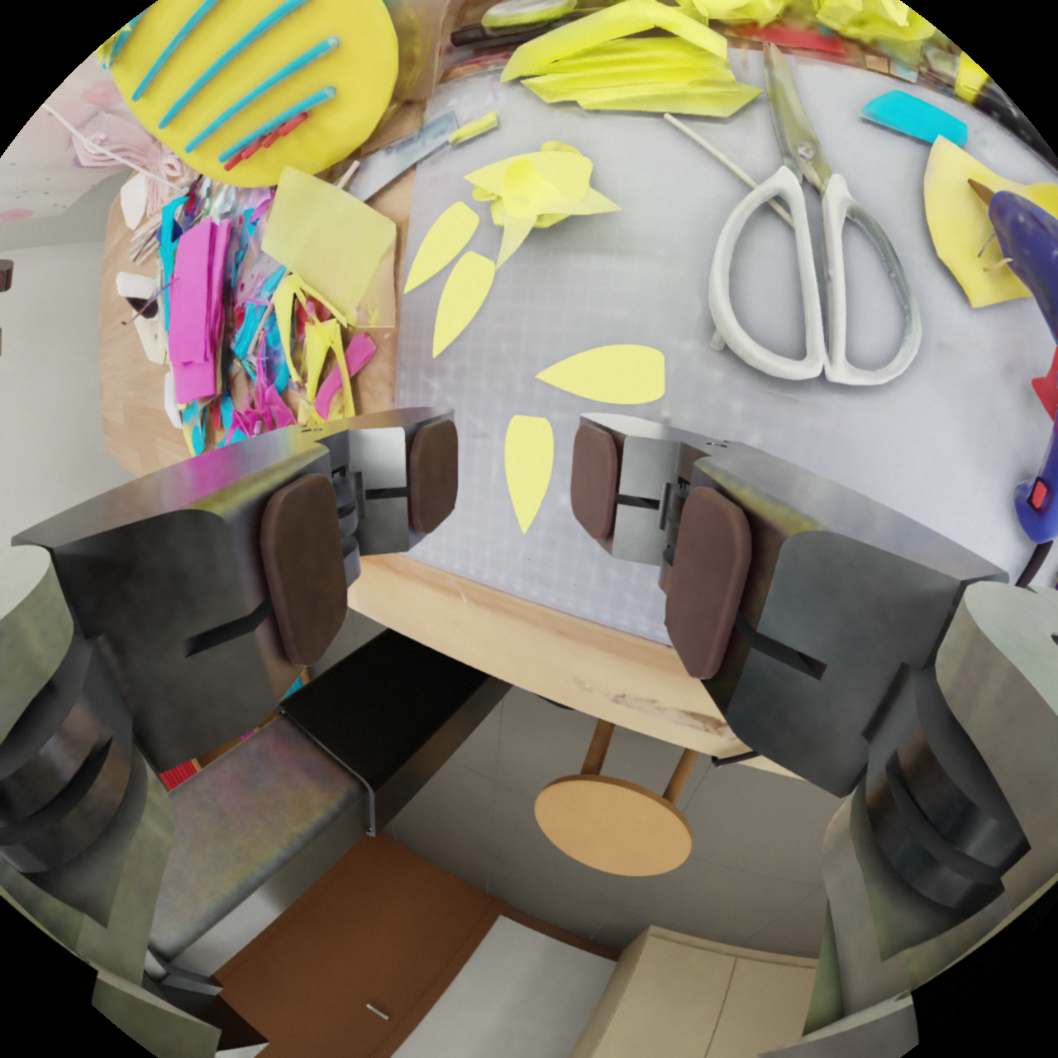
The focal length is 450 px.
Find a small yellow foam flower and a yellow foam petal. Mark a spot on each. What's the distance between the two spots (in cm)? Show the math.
Small yellow foam flower: at (516, 225), depth ≈ 15.3 cm
Yellow foam petal: at (531, 441), depth ≈ 20.8 cm
Difference across the image ≈ 8.4 cm
Depth difference = 20.8 - 15.3 = 5.5 cm
Straight-line distance = √(difference across the image² + depth difference²) = √(8.4² + 5.5²) = 10.0 cm
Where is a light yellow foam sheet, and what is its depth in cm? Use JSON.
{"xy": [344, 264], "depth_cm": 21.9}
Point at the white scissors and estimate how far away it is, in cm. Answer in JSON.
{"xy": [806, 155], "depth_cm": 10.5}
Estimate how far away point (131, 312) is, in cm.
44.2
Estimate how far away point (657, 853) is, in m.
0.658
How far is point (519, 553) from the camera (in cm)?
23.3
